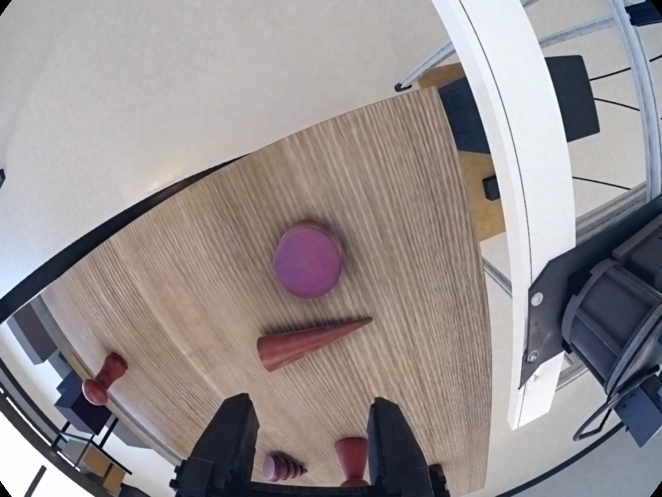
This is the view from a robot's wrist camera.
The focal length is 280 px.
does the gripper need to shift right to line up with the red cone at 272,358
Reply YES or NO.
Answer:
NO
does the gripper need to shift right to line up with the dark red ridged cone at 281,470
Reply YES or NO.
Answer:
NO
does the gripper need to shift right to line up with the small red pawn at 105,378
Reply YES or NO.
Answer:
NO
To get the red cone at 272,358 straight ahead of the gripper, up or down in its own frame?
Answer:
down
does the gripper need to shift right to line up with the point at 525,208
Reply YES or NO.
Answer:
YES
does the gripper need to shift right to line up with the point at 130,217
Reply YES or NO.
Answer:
NO
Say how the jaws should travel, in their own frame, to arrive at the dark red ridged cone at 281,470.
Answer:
left: 4.4 centimeters, then down: 19.3 centimeters, then forward: 5.2 centimeters
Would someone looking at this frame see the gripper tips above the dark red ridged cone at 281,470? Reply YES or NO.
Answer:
YES
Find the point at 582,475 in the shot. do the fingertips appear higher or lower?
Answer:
higher
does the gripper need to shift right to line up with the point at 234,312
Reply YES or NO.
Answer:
NO
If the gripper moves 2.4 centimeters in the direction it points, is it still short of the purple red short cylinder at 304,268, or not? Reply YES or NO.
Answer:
YES
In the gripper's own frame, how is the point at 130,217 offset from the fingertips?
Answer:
left: 19.2 centimeters, then up: 5.4 centimeters, then forward: 14.8 centimeters
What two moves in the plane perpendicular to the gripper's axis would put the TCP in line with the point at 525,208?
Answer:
right: 14.3 centimeters, then up: 7.6 centimeters
